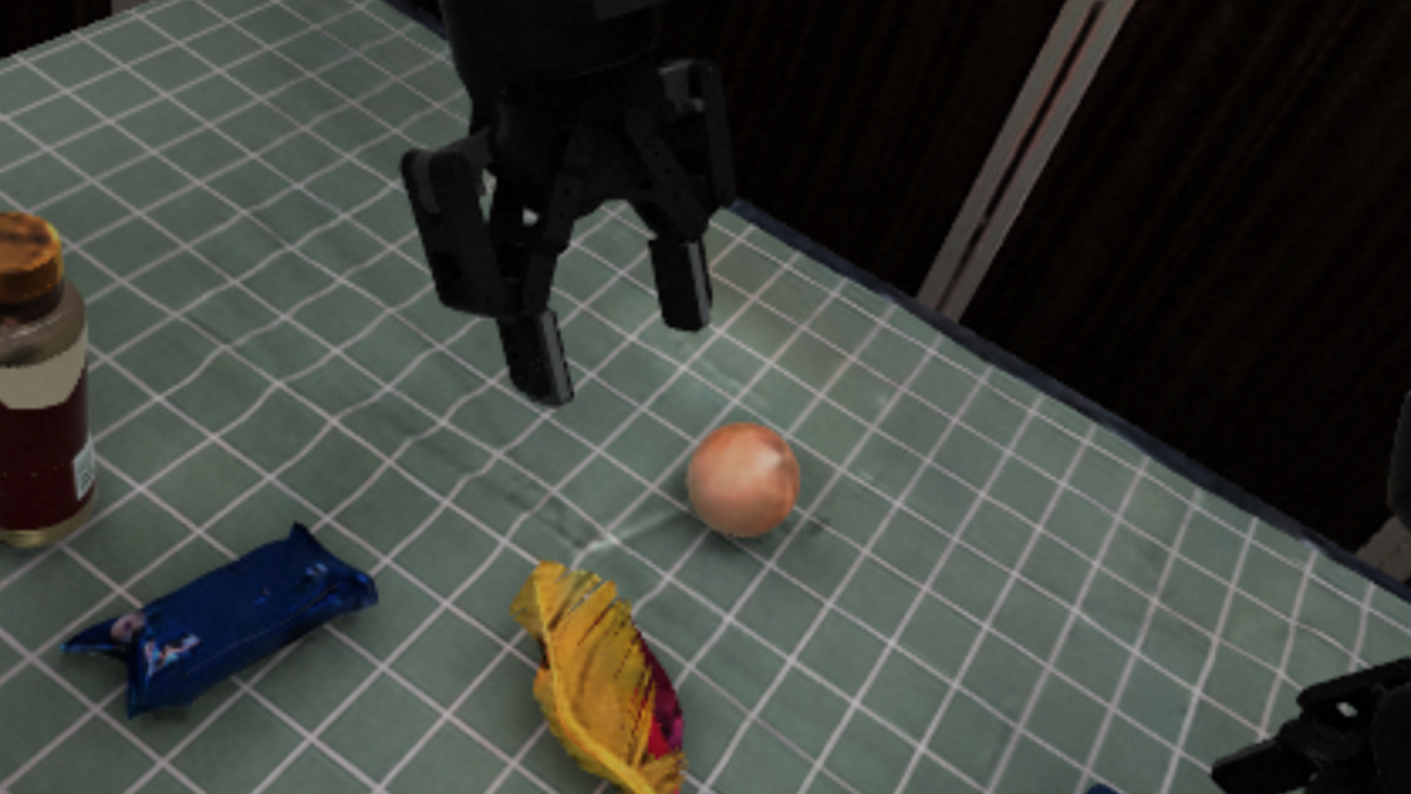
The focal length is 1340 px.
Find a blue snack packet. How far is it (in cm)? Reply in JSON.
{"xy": [254, 623], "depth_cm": 60.8}
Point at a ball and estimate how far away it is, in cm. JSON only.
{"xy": [734, 491], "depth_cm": 71.6}
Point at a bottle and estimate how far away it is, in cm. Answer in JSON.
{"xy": [48, 451], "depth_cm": 59.7}
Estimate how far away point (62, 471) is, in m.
0.612
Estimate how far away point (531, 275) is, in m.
0.473
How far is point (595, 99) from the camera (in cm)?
48.4
